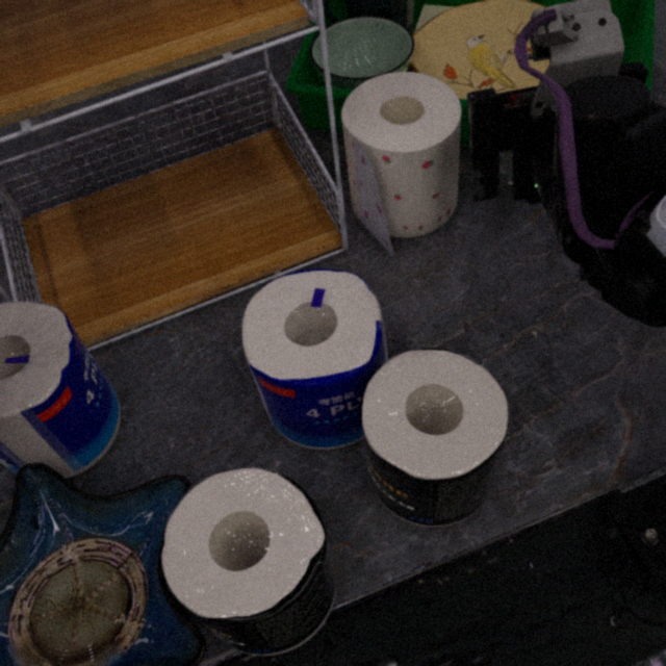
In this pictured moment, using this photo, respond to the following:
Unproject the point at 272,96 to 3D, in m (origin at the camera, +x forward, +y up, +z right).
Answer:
(0.792, 0.254, -0.065)

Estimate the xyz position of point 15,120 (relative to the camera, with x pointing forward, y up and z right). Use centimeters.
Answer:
(50.4, 14.5, -21.7)

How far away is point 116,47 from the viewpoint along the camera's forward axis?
1.738ft

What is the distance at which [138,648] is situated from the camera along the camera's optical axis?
522 mm

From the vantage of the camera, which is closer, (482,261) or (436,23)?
(482,261)

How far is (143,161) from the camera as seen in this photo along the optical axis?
32.87 inches

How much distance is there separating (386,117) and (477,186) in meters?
0.124

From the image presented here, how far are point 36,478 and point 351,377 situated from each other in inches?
10.66

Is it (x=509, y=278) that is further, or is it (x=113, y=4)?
(x=509, y=278)

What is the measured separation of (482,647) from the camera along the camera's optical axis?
1.701 feet

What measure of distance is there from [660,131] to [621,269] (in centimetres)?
8.5

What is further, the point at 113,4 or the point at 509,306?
the point at 509,306

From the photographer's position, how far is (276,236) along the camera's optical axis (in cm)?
73.5

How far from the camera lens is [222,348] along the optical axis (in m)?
0.683

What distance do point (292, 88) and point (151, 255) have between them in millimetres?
232

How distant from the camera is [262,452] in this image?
620 millimetres

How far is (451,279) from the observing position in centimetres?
70.3
